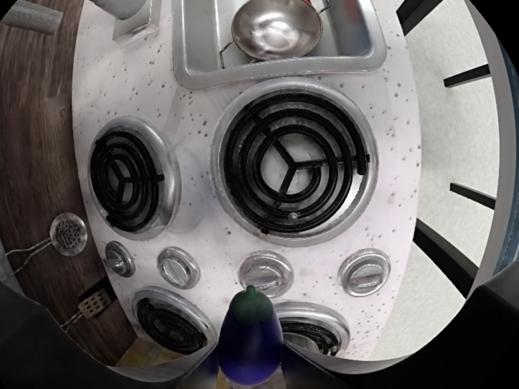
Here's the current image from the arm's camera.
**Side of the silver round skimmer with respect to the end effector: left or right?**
left

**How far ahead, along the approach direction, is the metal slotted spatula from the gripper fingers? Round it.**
7 cm

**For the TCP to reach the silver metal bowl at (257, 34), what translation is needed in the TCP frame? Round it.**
right 1 cm, up 24 cm and forward 15 cm

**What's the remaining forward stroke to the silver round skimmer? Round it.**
8 cm

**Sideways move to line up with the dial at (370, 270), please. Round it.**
right 11 cm

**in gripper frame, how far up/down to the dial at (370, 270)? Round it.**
up 1 cm

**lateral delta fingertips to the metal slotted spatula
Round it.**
left 21 cm

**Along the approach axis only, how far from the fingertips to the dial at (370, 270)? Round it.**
5 cm

